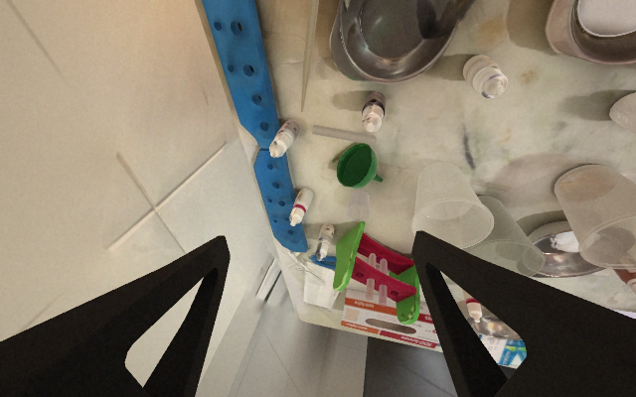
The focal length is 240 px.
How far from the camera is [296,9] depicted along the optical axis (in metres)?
0.222

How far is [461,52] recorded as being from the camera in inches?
8.40

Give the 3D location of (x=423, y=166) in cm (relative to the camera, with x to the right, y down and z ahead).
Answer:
(12.8, -3.9, 29.3)

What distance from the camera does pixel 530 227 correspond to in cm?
31.3

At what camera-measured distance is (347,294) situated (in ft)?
1.662

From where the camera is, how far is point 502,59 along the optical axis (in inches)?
8.26

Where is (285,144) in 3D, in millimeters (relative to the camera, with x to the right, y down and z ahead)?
(-35, -59, 263)

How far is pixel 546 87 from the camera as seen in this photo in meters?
0.215

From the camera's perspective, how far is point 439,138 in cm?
26.7

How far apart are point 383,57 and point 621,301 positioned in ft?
1.625

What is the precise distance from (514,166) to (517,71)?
0.102 m

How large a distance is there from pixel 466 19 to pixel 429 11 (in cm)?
3.1

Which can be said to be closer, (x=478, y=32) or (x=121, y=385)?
(x=121, y=385)

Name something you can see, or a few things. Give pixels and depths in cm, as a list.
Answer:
- blue rack (235,62): 25.1 cm
- dropper bottle (325,228): 39.0 cm
- translucent plastic test tube (330,131): 28.2 cm
- thin plastic dropper (307,60): 24.0 cm

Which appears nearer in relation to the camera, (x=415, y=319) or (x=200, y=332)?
(x=200, y=332)

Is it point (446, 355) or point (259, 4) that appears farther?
point (259, 4)

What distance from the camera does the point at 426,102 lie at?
247 millimetres

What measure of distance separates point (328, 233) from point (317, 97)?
20.4cm
